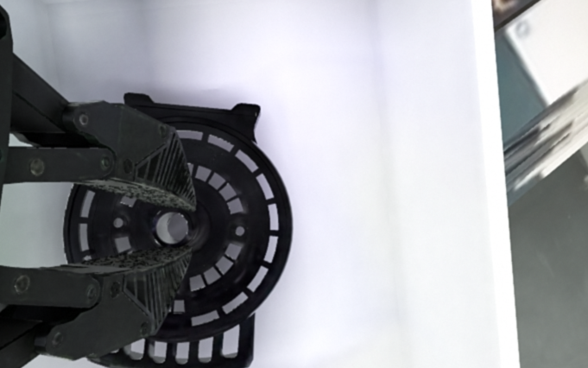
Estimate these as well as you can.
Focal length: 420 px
true distance the black fan motor cover @ x=237, y=130 to point x=380, y=319: 14.7 cm
foreground pick, point x=552, y=245 vs the black fan motor cover @ x=237, y=130: the black fan motor cover @ x=237, y=130
camera-to-point x=363, y=238 distance: 25.7 cm
camera range to point x=464, y=59: 16.2 cm
point x=380, y=319 camera range: 26.2 cm
